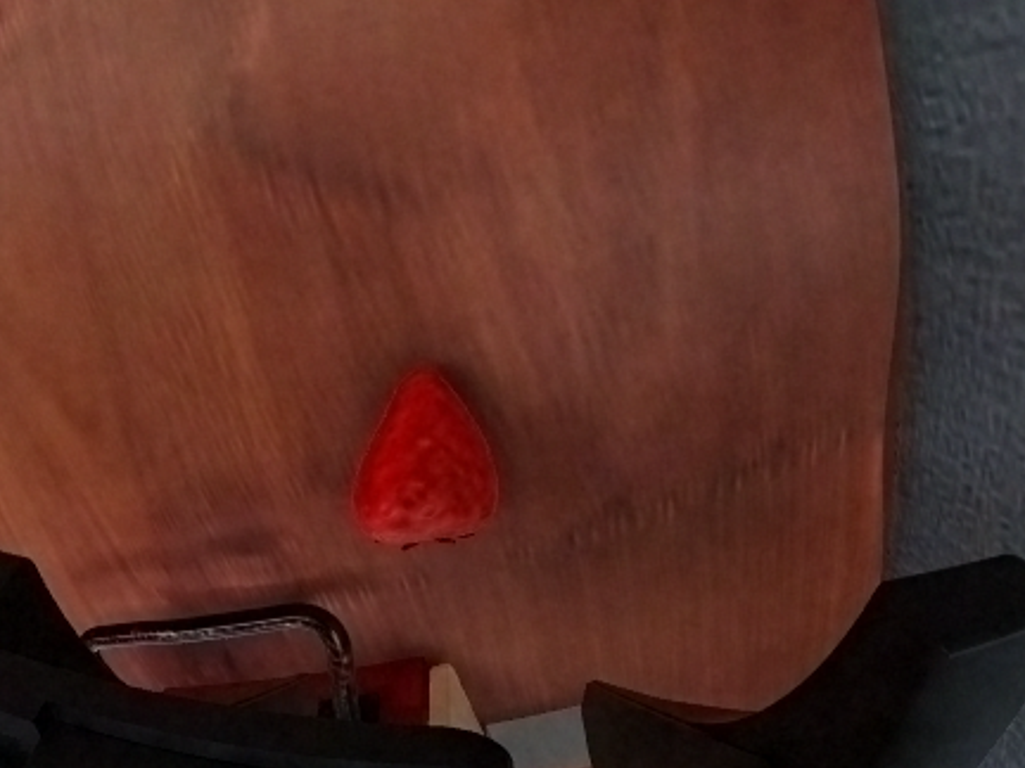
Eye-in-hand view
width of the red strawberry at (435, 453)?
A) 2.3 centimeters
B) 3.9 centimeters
B
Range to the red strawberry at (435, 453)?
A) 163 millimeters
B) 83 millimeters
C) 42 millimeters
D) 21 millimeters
A
